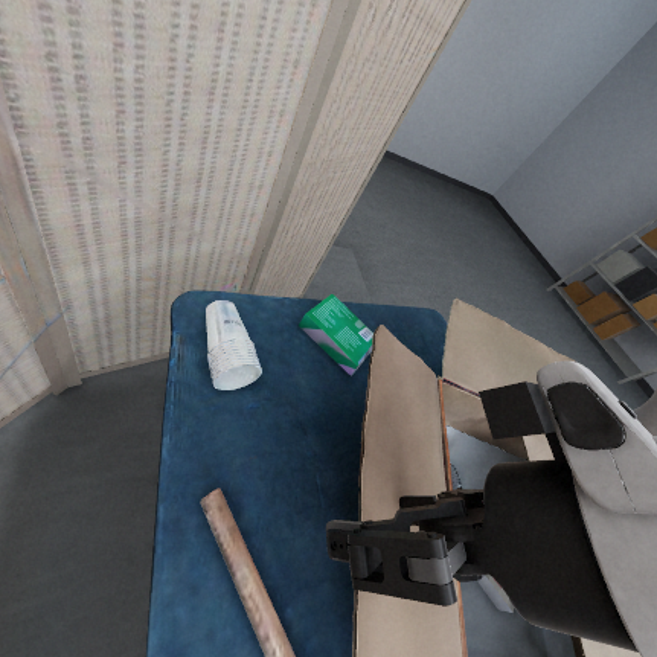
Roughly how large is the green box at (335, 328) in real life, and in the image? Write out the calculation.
Physical size ≈ 14.8 cm
Endpoints: (314, 307), (365, 358)
Apparent size = √((365 − 314)² + (358 − 307)²) = 72 px
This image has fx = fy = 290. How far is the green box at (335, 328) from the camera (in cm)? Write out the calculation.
Depth = focal length × physical size / apparent size = 290 × 14.8 / 72 = 59.6 cm
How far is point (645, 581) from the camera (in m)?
0.108
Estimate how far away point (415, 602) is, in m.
0.239
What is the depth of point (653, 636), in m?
0.106
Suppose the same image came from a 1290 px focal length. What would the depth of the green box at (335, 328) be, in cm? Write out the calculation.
Depth = focal length × physical size / apparent size = 1290 × 14.8 / 72 = 265.2 cm
